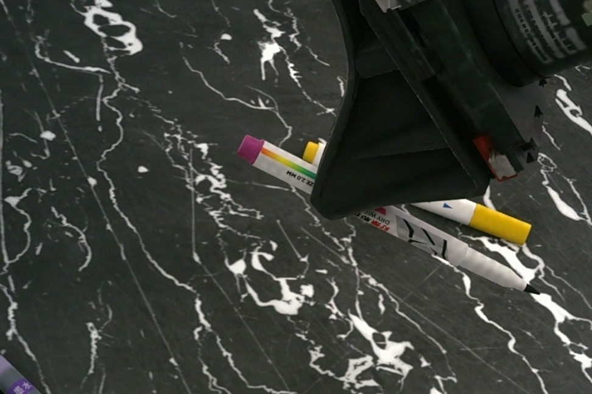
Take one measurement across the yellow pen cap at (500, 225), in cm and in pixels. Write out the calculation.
Real size: about 3.0 cm
Endpoints: (473, 214), (527, 236)
Size in pixels = sqrt((527 - 473)^2 + (236 - 214)^2) = 58 px
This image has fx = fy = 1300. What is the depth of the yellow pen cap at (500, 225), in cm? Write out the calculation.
Distance from the camera = focal length * real size / size in pixels = 1300 * 3.0 / 58 = 67.2 cm
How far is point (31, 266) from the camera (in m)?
0.57
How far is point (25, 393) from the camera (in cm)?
51.3
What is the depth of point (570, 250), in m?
0.68
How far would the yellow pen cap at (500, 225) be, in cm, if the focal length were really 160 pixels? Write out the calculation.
Distance from the camera = focal length * real size / size in pixels = 160 * 3.0 / 58 = 8.3 cm
